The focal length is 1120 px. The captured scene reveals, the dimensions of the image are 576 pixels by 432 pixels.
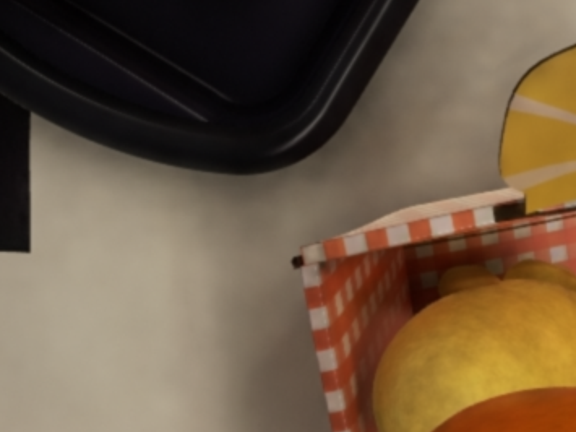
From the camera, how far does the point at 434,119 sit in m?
0.35

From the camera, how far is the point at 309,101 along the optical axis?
317mm

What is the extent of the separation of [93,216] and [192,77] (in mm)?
54

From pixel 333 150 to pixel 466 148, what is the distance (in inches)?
1.66

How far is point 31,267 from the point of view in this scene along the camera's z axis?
0.36 meters

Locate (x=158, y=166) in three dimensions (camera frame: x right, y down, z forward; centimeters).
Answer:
(-4.0, -1.5, 35.3)

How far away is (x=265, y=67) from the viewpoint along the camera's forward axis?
34.5cm

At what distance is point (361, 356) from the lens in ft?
0.93

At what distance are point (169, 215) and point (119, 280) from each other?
0.03m

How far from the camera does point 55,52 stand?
318mm

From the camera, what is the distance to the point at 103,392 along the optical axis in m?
0.37

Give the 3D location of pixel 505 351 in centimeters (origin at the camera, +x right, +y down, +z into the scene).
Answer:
(5.0, 3.1, 25.4)

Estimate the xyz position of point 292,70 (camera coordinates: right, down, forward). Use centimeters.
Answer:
(0.2, -4.4, 34.5)

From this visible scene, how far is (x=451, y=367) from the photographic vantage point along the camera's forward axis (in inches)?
9.74

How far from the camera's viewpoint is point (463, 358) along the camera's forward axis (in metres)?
0.25
